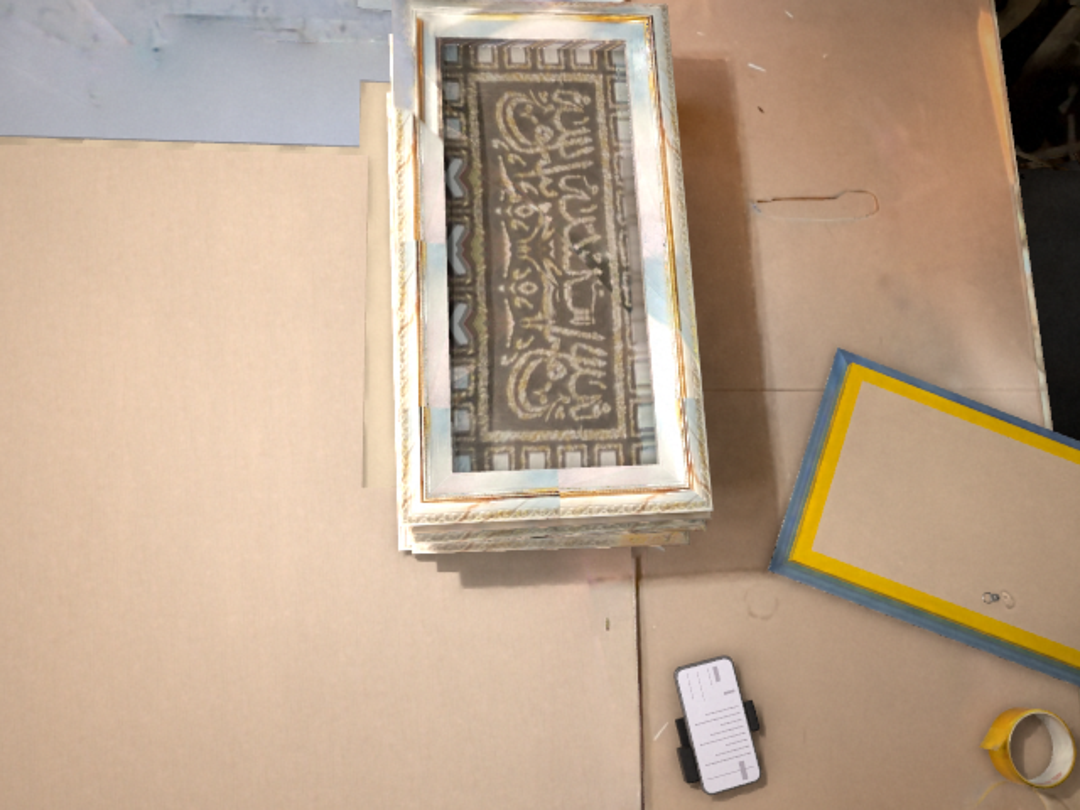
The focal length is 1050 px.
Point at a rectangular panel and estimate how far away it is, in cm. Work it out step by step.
Pixel: (996, 508)
Edges: (969, 646), (1050, 430)
Span in the image = sqrt((1050 - 969)**2 + (646 - 430)**2) = 231 px
Actual span ~ 28.0 cm
Distance = focal length * actual span / span in the image = 1050 * 28.0 / 231 = 127.3 cm
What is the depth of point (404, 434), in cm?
93.9
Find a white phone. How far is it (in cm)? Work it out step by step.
Pixel: (709, 694)
Edges: (713, 658), (721, 792)
Span in the image = sqrt((721 - 713)**2 + (792 - 658)**2) = 134 px
Actual span ~ 13.6 cm
Distance = focal length * actual span / span in the image = 1050 * 13.6 / 134 = 106.6 cm
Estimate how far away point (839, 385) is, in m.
1.231
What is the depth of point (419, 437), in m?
0.936
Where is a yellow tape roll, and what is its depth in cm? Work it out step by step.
Pixel: (1001, 731)
Edges: (1012, 781), (1052, 712)
Span in the image = sqrt((1052 - 1012)**2 + (781 - 712)**2) = 80 px
Actual span ~ 8.6 cm
Distance = focal length * actual span / span in the image = 1050 * 8.6 / 80 = 112.9 cm
